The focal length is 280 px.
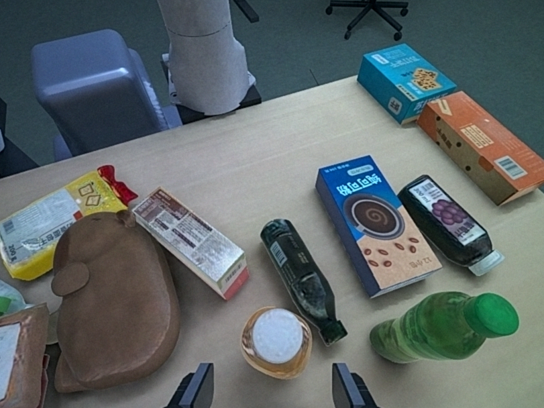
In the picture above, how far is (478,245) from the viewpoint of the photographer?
1.231ft

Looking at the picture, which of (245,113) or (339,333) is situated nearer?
(339,333)

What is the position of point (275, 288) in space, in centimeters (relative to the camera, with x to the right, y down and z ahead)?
(0.6, 12.3, 39.2)

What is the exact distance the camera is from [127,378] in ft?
0.961

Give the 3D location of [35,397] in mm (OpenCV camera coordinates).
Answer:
(-236, 195, 268)

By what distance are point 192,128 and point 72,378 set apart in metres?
0.440

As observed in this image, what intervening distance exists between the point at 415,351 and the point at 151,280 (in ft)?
0.992

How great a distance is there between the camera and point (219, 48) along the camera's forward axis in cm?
49.0

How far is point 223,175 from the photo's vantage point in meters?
0.502

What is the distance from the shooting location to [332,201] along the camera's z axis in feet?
1.393

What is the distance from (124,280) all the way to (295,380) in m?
0.240

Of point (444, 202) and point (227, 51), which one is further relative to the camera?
point (227, 51)

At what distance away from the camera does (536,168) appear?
1.460 ft

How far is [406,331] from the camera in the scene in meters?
0.265

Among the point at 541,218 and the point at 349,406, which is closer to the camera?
the point at 349,406

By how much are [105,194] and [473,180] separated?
24.32 inches

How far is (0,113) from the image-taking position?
1.889 feet

